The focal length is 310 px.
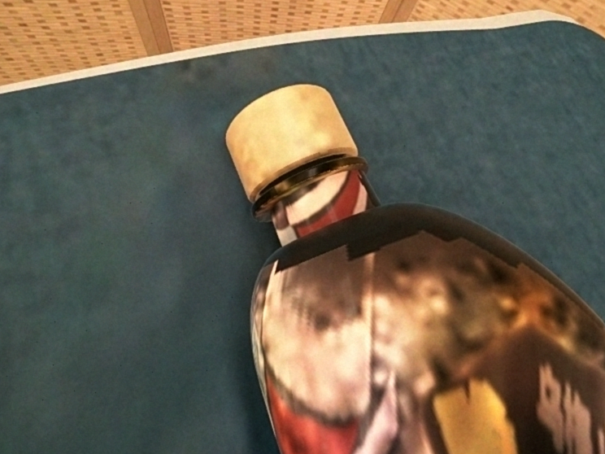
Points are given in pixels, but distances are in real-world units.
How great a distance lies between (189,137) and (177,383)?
8.0cm

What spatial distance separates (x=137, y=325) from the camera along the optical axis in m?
0.093

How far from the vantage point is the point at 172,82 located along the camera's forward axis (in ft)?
0.373

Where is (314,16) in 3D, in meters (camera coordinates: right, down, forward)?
(0.022, -0.447, 0.642)

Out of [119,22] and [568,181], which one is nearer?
[568,181]

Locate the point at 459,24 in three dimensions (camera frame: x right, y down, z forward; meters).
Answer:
(0.079, -0.103, 0.157)

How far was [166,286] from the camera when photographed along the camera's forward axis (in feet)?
0.319

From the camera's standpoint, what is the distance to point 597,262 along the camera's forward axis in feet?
0.443

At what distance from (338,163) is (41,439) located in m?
0.105

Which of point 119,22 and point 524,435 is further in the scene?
point 119,22

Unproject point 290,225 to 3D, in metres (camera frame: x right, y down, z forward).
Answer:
(-0.003, -0.001, 0.072)

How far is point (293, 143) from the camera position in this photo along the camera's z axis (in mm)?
69

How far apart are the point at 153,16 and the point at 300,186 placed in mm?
725

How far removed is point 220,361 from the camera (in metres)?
0.096

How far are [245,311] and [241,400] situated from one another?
25 millimetres

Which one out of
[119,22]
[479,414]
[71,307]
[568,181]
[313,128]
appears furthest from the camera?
[119,22]

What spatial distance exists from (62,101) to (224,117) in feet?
0.184

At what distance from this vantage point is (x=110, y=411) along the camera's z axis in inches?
3.43

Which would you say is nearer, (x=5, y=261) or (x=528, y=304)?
(x=528, y=304)

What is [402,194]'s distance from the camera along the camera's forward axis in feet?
0.404

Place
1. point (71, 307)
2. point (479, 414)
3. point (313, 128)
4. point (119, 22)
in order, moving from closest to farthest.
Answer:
point (479, 414) → point (313, 128) → point (71, 307) → point (119, 22)

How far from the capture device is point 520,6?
0.556 metres

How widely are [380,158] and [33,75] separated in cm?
88.9
